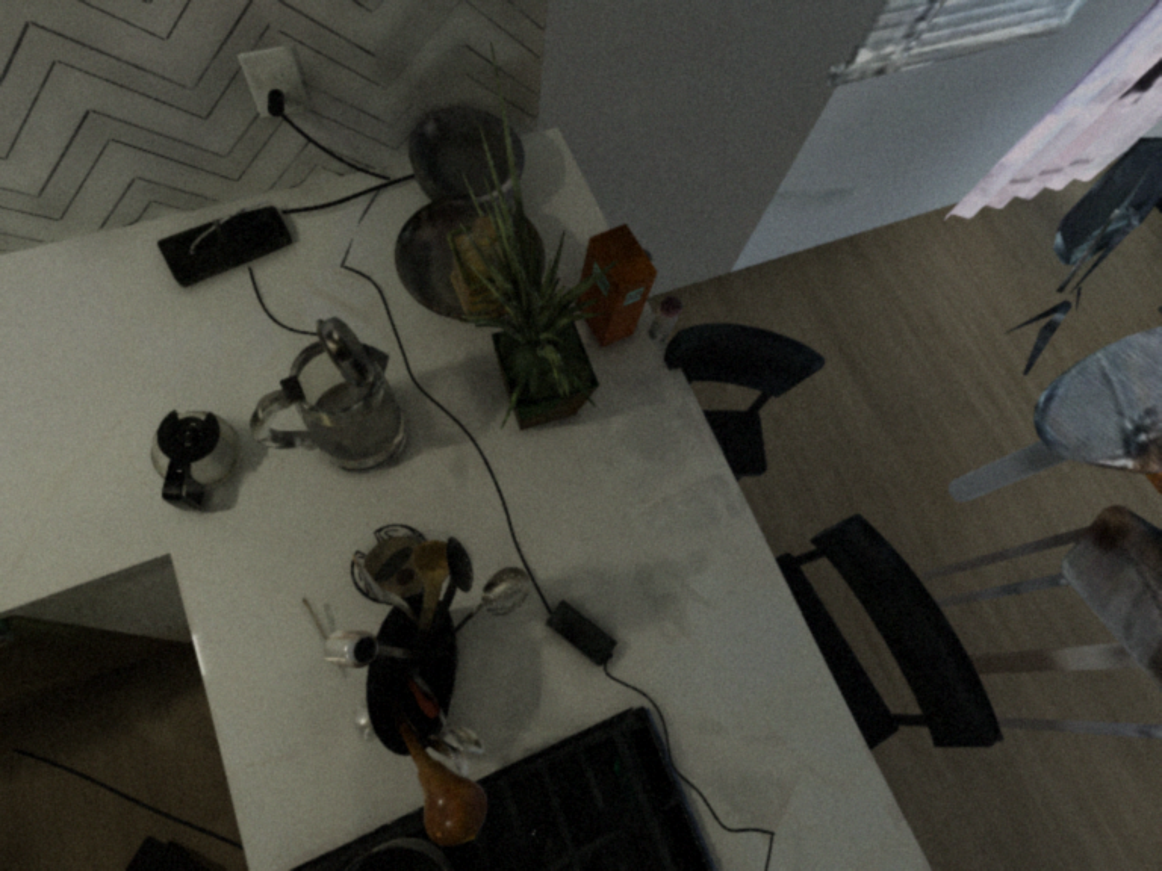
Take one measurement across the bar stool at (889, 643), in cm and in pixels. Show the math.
Physical span ≈ 43.3 cm
Endpoints: (830, 526), (941, 746)
Apparent span = √((941 − 830)² + (746 − 526)²) = 246 px
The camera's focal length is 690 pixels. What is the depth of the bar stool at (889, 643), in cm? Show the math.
Distance = focal length × physical span / apparent span = 690 × 43.3 / 246 = 121.5 cm
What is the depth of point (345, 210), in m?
1.35
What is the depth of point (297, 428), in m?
1.19
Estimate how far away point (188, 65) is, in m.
1.05
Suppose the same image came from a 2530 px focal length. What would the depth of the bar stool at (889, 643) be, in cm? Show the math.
Distance = focal length × physical span / apparent span = 2530 × 43.3 / 246 = 445.3 cm
